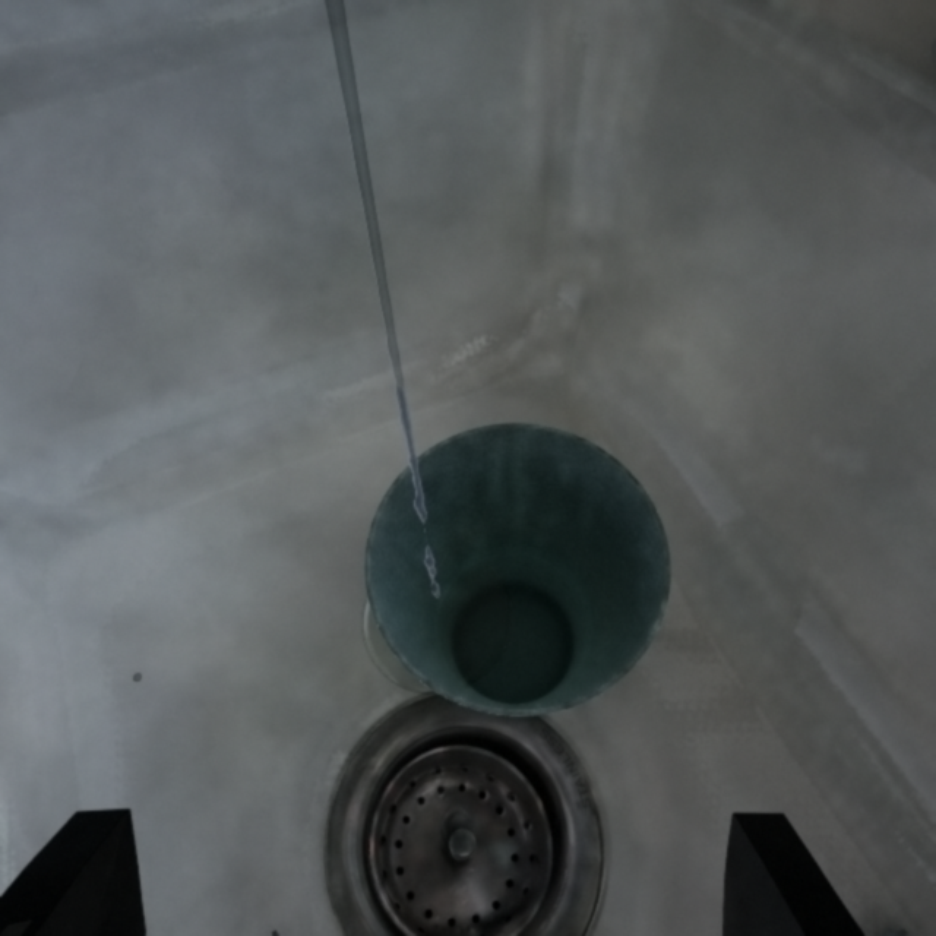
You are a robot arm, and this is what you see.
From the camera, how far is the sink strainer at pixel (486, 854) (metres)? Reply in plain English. The sink strainer at pixel (486, 854) sits 0.287 meters from the camera.
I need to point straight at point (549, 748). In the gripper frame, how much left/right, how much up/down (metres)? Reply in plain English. In the gripper's own frame, pointing the fingers straight at point (549, 748) calls for a shift of 0.042 meters to the right and 0.102 meters down.
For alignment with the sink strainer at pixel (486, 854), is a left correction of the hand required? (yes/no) No.
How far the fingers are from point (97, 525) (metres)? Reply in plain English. Straight-line range from the fingertips to point (97, 525): 0.294 meters.
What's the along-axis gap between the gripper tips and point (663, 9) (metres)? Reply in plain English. Ignoring sideways offset, point (663, 9) is ahead of the fingertips along the approach axis by 0.194 meters.
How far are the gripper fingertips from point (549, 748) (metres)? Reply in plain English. Distance from the fingertips to point (549, 748): 0.199 meters.
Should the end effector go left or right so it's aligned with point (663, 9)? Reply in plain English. From the hand's current position, point (663, 9) is to the right.
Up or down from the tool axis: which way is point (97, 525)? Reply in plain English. In the gripper frame, pointing straight at point (97, 525) requires the gripper to move down.
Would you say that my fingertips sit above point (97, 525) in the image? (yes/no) No.
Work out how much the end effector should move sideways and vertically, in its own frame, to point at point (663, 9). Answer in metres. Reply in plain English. The in-plane displacement from the gripper axis to point (663, 9) amounts to 0.084 meters to the right and 0.206 meters up.
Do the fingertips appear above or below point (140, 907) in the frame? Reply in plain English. The fingertips appear above point (140, 907) in the frame.
